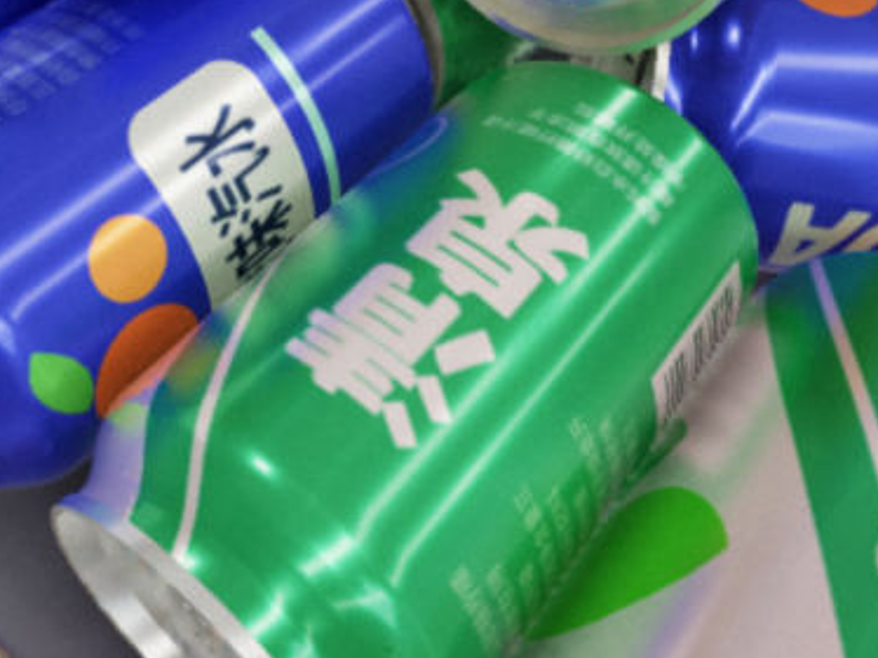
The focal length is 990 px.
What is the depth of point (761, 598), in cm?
11.7
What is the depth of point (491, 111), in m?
0.165
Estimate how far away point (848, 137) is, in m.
0.180
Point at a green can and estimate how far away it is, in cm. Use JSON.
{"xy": [299, 494], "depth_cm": 11.6}
